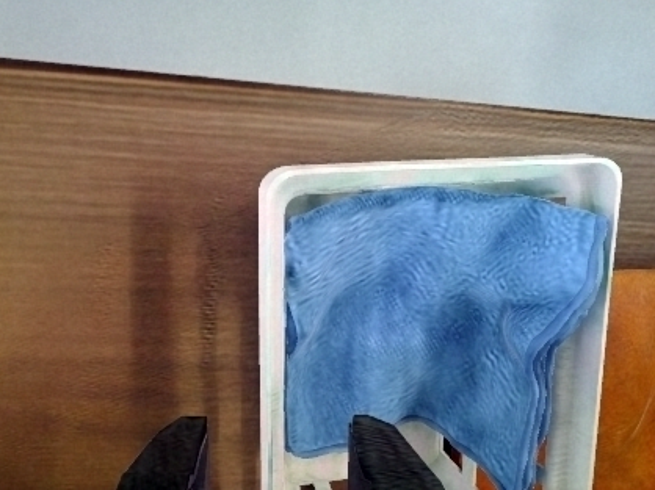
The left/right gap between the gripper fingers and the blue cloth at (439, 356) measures 5 cm to the right.
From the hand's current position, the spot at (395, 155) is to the right.
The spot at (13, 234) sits 11 cm from the gripper's fingertips.
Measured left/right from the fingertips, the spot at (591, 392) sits 9 cm to the right.
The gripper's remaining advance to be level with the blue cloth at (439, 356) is 7 cm.
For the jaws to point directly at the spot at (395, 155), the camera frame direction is up.
